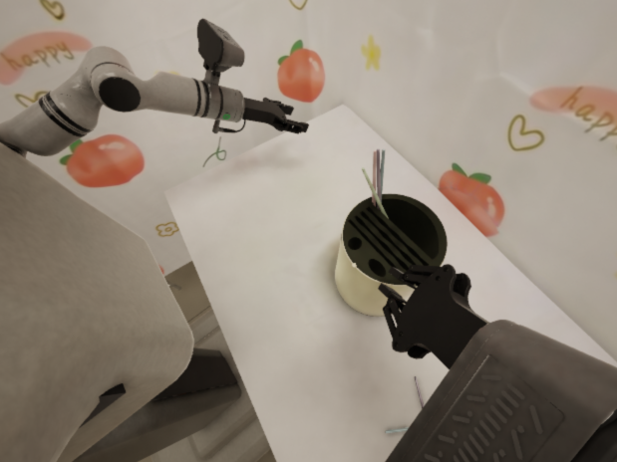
I'd like to know which is nearer the camera: point (222, 245) or point (580, 406). Answer in a sentence.
Point (580, 406) is in front.

I'd like to know which is nearer the camera: point (452, 457) or point (213, 210). Answer in a sentence.
Point (452, 457) is in front.

I'd like to know which is nearer the camera: point (365, 275) or point (399, 172). Answer in a sentence.
Point (365, 275) is in front.

In three-dimensional space, how far apart are point (399, 172) and point (580, 406)? Tell me briefly.
Close to 0.643 m.

What's the z-distance of point (551, 442) from the camera? Answer in a sentence.
It's 0.062 m away.

